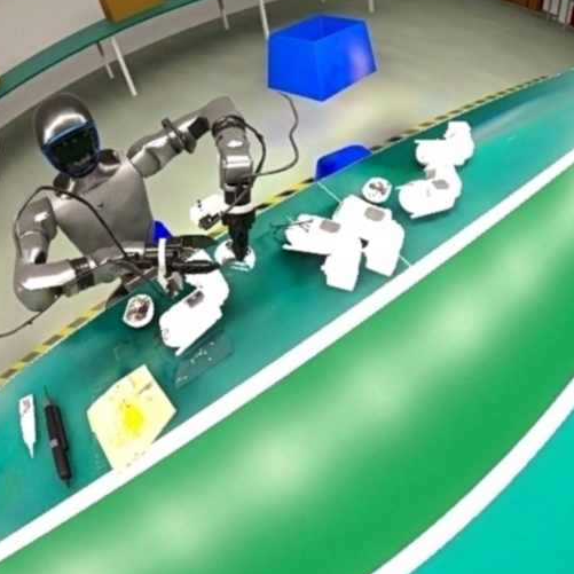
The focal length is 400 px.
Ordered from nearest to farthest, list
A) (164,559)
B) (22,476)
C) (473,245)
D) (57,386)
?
(164,559), (22,476), (57,386), (473,245)

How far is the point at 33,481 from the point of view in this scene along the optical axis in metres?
0.689

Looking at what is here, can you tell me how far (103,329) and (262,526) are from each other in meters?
0.600

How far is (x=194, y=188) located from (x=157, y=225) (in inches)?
40.06

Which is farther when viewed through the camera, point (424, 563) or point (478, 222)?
point (478, 222)

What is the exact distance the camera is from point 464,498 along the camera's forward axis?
1.900 feet

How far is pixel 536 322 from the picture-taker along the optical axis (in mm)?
766

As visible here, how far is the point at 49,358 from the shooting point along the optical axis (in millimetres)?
882

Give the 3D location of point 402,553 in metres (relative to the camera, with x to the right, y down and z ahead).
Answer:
(0.197, 0.438, 0.541)

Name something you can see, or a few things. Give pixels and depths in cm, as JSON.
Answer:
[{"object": "beige board", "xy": [147, 410], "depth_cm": 76.1}, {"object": "dark teal rectangle", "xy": [186, 363], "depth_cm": 81.9}]

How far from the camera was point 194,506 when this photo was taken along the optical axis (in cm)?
63.8

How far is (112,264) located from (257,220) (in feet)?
1.501

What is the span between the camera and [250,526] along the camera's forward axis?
0.607 meters

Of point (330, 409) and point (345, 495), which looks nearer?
point (345, 495)

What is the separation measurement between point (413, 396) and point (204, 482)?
42.5 cm

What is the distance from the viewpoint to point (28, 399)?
0.810 m

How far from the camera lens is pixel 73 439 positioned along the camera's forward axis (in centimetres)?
74.3

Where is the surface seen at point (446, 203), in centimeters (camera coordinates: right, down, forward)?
(40.5, -22.0, 95.7)
